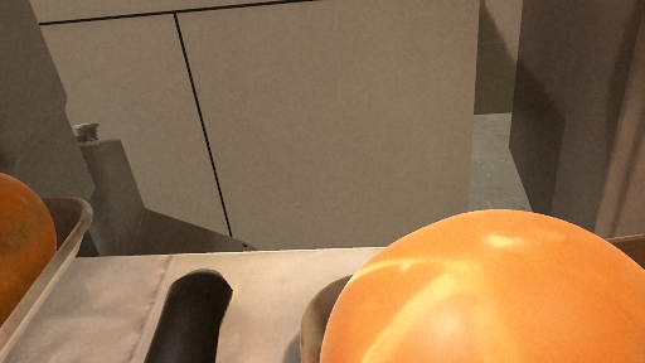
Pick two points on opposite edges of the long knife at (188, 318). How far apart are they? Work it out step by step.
Physical size ≈ 2.5 cm
Edges: (161, 311), (220, 327)
Size in pixels = √((220 − 161)² + (327 − 311)²) = 61 px
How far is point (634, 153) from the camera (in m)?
0.917
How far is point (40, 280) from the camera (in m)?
0.226
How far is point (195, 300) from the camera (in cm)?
20.8
